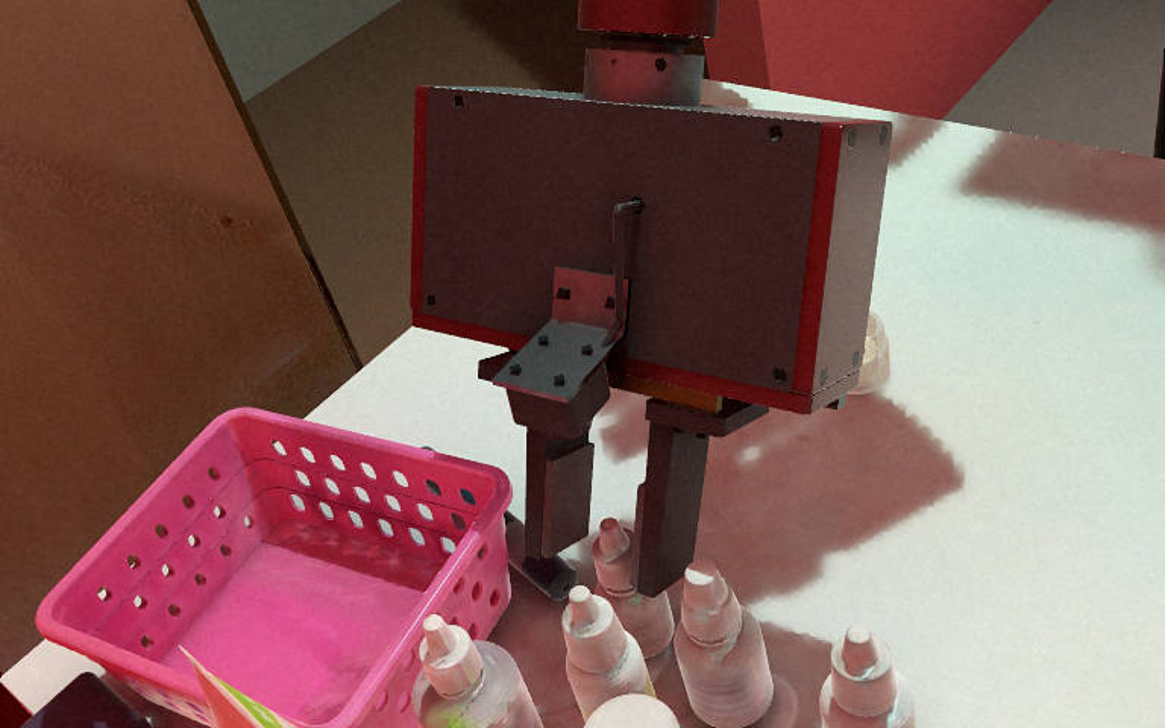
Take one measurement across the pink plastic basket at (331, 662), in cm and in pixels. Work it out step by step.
Actual size ≈ 16.0 cm
Edge pixels: (103, 536), (491, 630)
Size in pixels = sqrt((491 - 103)^2 + (630 - 536)^2) = 399 px
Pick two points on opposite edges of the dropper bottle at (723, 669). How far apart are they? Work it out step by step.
Actual size ≈ 2.9 cm
Edge pixels: (684, 679), (767, 660)
Size in pixels = sqrt((767 - 684)^2 + (679 - 660)^2) = 85 px
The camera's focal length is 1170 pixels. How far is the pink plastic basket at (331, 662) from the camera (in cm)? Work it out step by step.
Distance = focal length * actual size / size in pixels = 1170 * 16.0 / 399 = 46.9 cm
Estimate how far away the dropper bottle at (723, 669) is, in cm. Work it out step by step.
Distance = focal length * actual size / size in pixels = 1170 * 2.9 / 85 = 39.9 cm
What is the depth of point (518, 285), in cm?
38.2
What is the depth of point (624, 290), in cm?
35.8
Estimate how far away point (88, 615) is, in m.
0.459
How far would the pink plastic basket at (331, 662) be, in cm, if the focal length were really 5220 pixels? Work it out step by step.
Distance = focal length * actual size / size in pixels = 5220 * 16.0 / 399 = 209.3 cm
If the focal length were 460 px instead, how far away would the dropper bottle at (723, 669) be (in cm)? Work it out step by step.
Distance = focal length * actual size / size in pixels = 460 * 2.9 / 85 = 15.7 cm
